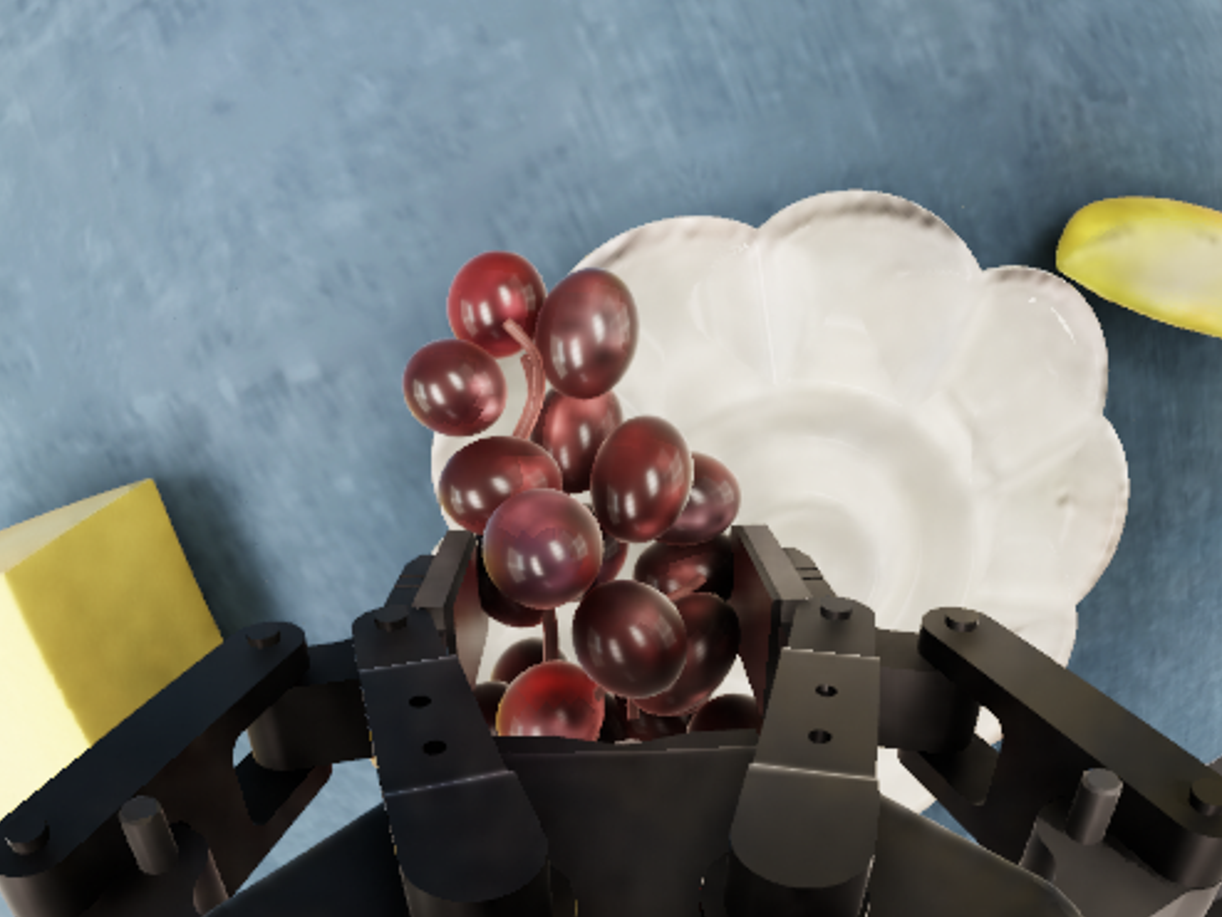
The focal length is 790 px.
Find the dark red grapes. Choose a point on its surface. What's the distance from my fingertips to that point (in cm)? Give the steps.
Where the fingertips would meet: pixel (608, 581), depth ≈ 15.4 cm
Dark red grapes: pixel (526, 482), depth ≈ 13.1 cm
Ahead = object depth - fingertip depth = 13.1 - 15.4 = -2.3 cm
Right of the fingertips ≈ -1.4 cm
Down from the fingertips ≈ -1.9 cm
Distance = sqrt(ahead^2 + right^2 + down^2) = sqrt((-2.3)^2 + (-1.4)^2 + (-1.9)^2) = 3.3 cm
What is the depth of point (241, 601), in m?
0.215
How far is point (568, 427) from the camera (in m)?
0.142
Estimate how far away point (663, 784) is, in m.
0.078
